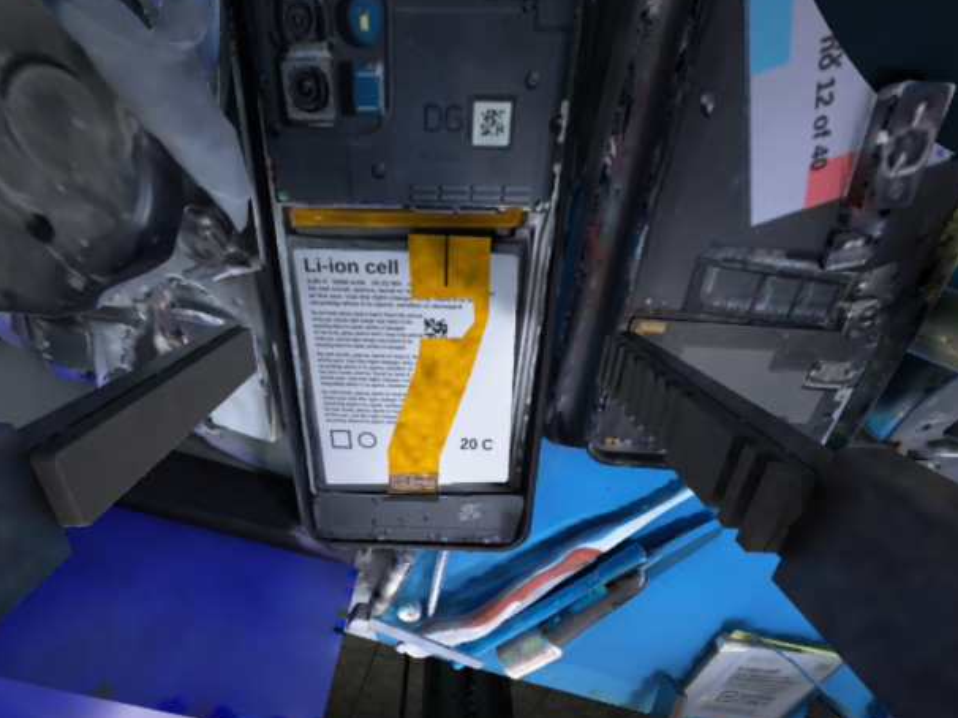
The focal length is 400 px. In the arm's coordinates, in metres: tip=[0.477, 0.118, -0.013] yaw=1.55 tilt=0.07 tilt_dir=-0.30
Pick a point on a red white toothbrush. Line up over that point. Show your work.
Red white toothbrush: at (481, 620)
Spot straight below the gripper: (430, 323)
Gap right in the image ≈ 0.026 m
Gap up in the image ≈ -0.143 m
Image right, in the arm's axes = (cos(yaw), sin(yaw)) = (cos(1.55), sin(1.55)) = (0.021, 1.000)
Image up, in the arm's axes = (-sin(yaw), cos(yaw)) = (-1.000, 0.021)
Move = gap right × image right + gap up × image up = 0.026 × (0.021, 1.000) + (-0.143) × (-1.000, 0.021) = (0.144, 0.023) m
Target = tip + move = (0.477, 0.118) + (0.144, 0.023) = (0.621, 0.141) m
Length of the move = √(0.144² + 0.023²) = 0.146 m
Lined up before moving (within 0.02 m)? 0.146 ≥ 0.02, so no
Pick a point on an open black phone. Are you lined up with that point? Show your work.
Open black phone: at (367, 157)
Spot straight below the gripper: (430, 323)
Gap right in the image ≈ -0.016 m
Gap up in the image ≈ 0.042 m
Image right, in the arm's axes = (cos(yaw), sin(yaw)) = (cos(1.55), sin(1.55)) = (0.021, 1.000)
Image up, in the arm's axes = (-sin(yaw), cos(yaw)) = (-1.000, 0.021)
Move = gap right × image right + gap up × image up = -0.016 × (0.021, 1.000) + 0.042 × (-1.000, 0.021) = (-0.042, -0.015) m
Target = tip + move = (0.477, 0.118) + (-0.042, -0.015) = (0.435, 0.103) m
Length of the move = √((-0.042)² + (-0.015)²) = 0.045 m
Lined up (within 0.02 m)? 0.045 ≥ 0.02, so no
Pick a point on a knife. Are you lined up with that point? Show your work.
Knife: at (666, 557)
Spot straight below the gripper: (430, 323)
Gap right in the image ≈ 0.104 m
Gap up in the image ≈ -0.107 m
Image right, in the arm's axes = (cos(yaw), sin(yaw)) = (cos(1.55), sin(1.55)) = (0.021, 1.000)
Image up, in the arm's axes = (-sin(yaw), cos(yaw)) = (-1.000, 0.021)
Move = gap right × image right + gap up × image up = 0.104 × (0.021, 1.000) + (-0.107) × (-1.000, 0.021) = (0.109, 0.102) m
Target = tip + move = (0.477, 0.118) + (0.109, 0.102) = (0.586, 0.220) m
Length of the move = √(0.109² + 0.102²) = 0.149 m
Lined up (within 0.02 m)? 0.149 ≥ 0.02, so no
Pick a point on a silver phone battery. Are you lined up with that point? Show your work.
Silver phone battery: at (769, 688)
Spot straight below the gripper: (430, 323)
Gap right in the image ≈ 0.187 m
Gap up in the image ≈ -0.207 m
Image right, in the arm's axes = (cos(yaw), sin(yaw)) = (cos(1.55), sin(1.55)) = (0.021, 1.000)
Image up, in the arm's axes = (-sin(yaw), cos(yaw)) = (-1.000, 0.021)
Move = gap right × image right + gap up × image up = 0.187 × (0.021, 1.000) + (-0.207) × (-1.000, 0.021) = (0.211, 0.183) m
Target = tip + move = (0.477, 0.118) + (0.211, 0.183) = (0.688, 0.301) m
Length of the move = √(0.211² + 0.183²) = 0.279 m
Lined up (within 0.02 m)? 0.279 ≥ 0.02, so no
